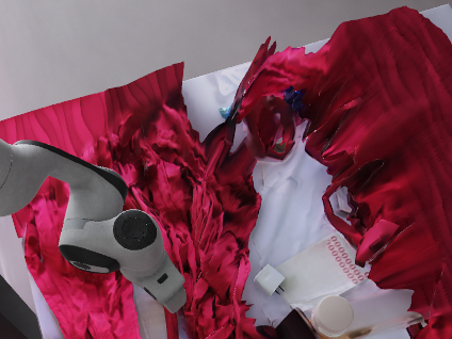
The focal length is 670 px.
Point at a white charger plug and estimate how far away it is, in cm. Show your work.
Location: (264, 283)
Opposite edges: (262, 291), (280, 272)
Apparent span = √((280 - 262)² + (291 - 272)²) = 26 px
Real span ≈ 5.6 cm
Depth = focal length × real span / apparent span = 670 × 5.6 / 26 = 144.3 cm
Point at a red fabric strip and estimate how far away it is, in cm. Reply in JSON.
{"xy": [173, 336], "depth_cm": 144.7}
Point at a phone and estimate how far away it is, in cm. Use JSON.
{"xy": [303, 337], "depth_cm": 132.0}
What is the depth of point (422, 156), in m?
1.55
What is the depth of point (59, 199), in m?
1.52
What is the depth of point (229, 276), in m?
1.44
